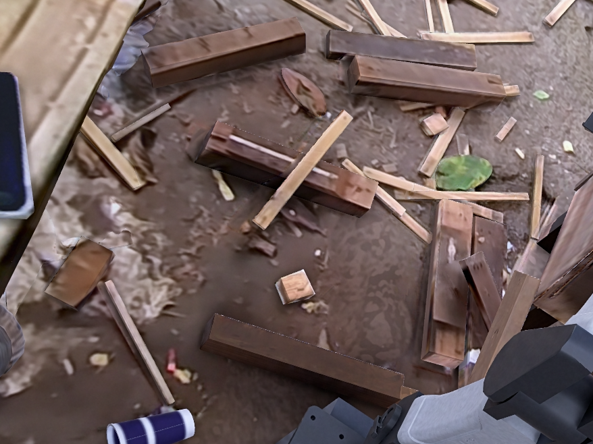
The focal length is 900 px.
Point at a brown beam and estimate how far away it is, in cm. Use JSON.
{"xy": [183, 57], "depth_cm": 144.8}
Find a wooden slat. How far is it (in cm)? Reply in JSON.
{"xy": [134, 332], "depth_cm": 126.2}
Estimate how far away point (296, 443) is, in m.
1.013
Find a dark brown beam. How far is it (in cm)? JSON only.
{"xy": [277, 352], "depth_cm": 128.0}
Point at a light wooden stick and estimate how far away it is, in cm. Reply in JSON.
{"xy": [120, 159], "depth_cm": 137.3}
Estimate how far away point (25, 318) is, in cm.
122.3
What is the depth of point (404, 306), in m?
1.466
